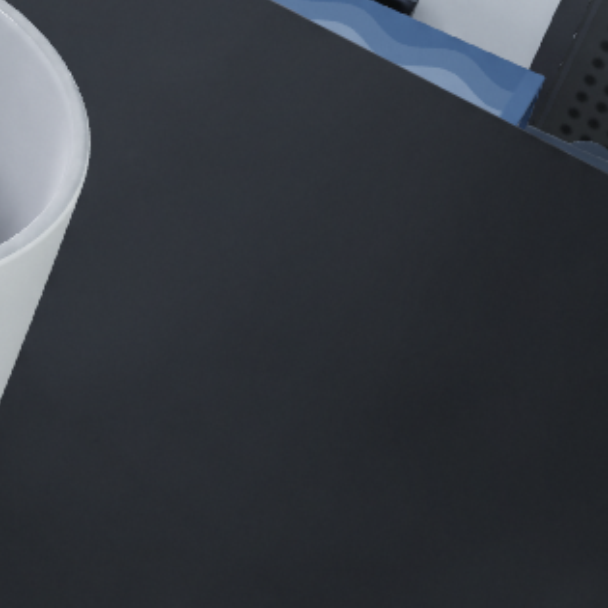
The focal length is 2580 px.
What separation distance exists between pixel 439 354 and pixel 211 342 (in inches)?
2.21

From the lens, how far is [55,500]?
545 millimetres

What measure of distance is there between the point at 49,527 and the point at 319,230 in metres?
0.12

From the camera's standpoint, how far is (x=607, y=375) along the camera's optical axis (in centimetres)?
62.1

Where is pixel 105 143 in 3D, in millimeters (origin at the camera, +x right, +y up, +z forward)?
(-48, 39, 628)

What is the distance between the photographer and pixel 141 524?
1.797 ft

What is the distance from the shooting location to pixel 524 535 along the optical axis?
577mm

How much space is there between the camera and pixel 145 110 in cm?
64.0

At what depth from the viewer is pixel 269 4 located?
0.68m

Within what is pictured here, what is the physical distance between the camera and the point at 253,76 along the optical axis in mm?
661

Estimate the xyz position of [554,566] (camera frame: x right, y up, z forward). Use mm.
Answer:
(56, -58, 573)

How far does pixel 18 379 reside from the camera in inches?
22.30

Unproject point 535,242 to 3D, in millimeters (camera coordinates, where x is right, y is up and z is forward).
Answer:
(57, 15, 647)

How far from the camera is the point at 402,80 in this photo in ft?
2.22
